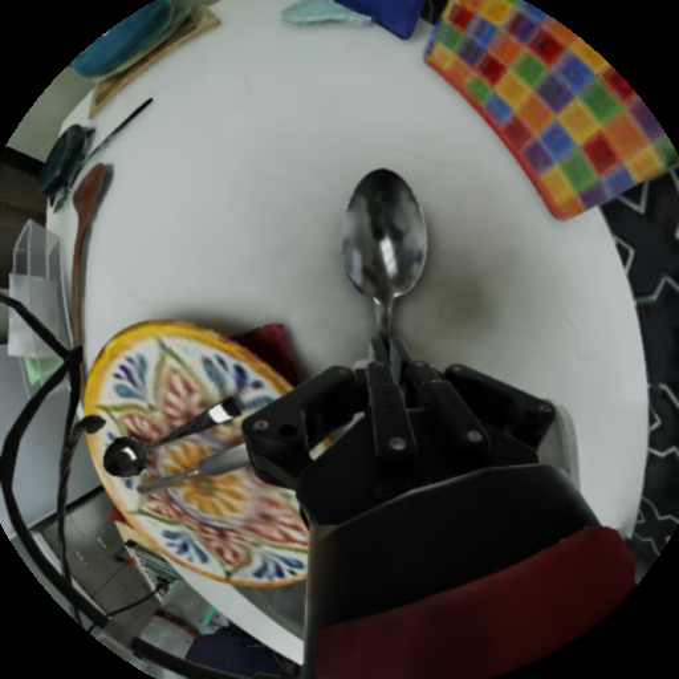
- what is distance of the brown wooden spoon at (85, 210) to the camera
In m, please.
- roughly 0.192 m
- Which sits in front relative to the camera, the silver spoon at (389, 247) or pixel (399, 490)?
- pixel (399, 490)
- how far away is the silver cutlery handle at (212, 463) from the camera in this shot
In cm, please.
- roughly 16.8 cm
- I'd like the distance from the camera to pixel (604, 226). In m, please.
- roughly 0.158 m
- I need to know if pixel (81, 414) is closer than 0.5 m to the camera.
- yes
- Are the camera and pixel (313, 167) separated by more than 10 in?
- no
